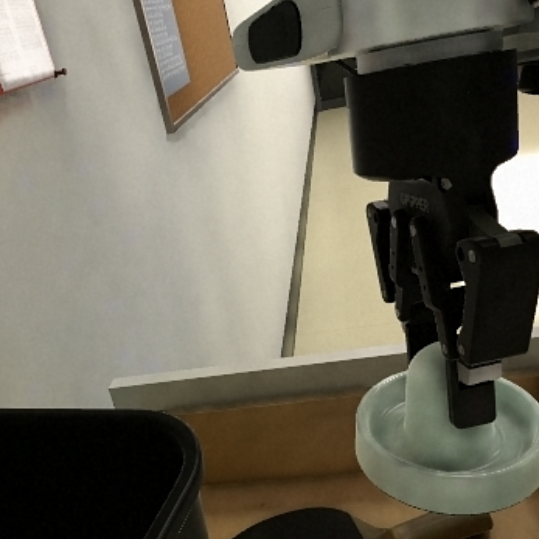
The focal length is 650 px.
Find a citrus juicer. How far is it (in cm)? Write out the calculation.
Pixel: (393, 423)
Endpoints: (366, 392), (538, 487)
Span in the image = sqrt((538 - 366)**2 + (487 - 392)**2) = 196 px
Real span ~ 10.1 cm
Distance = focal length * real span / span in the image = 650 * 10.1 / 196 = 33.5 cm
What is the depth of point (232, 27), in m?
1.994
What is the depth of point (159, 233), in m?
1.006
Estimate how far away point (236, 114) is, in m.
1.860
